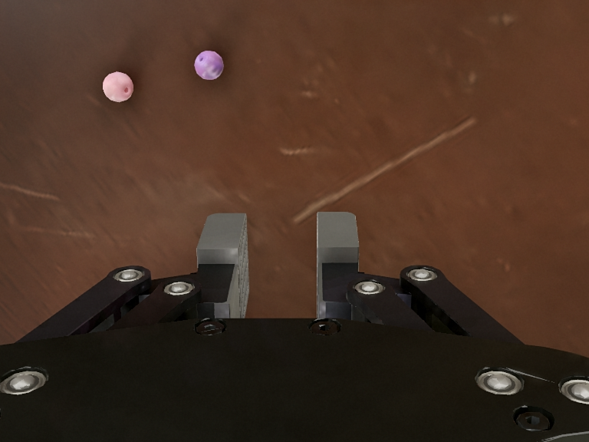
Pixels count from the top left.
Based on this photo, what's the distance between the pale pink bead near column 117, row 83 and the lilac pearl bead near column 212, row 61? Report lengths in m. 0.023 m
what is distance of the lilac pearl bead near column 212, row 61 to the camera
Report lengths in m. 0.184 m
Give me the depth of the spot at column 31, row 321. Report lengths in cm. 21.7 cm
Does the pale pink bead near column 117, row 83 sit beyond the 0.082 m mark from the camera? yes
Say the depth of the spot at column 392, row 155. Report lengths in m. 0.199 m
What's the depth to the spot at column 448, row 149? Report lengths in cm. 19.8 cm
